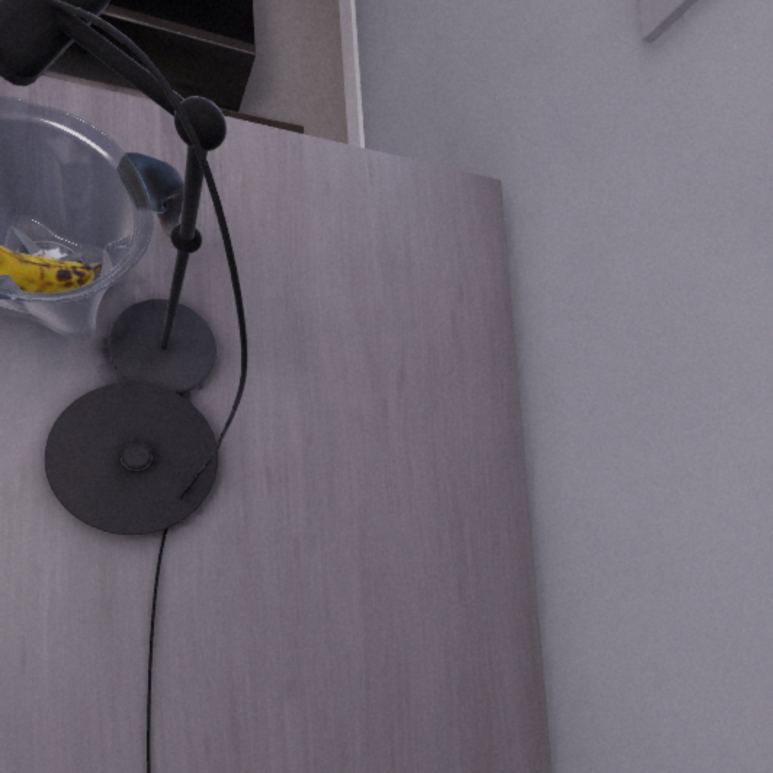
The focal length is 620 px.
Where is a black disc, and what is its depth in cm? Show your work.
Position in the image: (141, 458)
Opposite edges: (131, 382), (131, 534)
Size in the image = 534 - 382 = 152 px
Physical size ≈ 17.4 cm
Depth = focal length × physical size / size in the image = 620 × 17.4 / 152 = 71.0 cm
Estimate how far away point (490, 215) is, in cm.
101.3
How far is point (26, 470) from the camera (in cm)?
68.1
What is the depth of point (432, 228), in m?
0.958
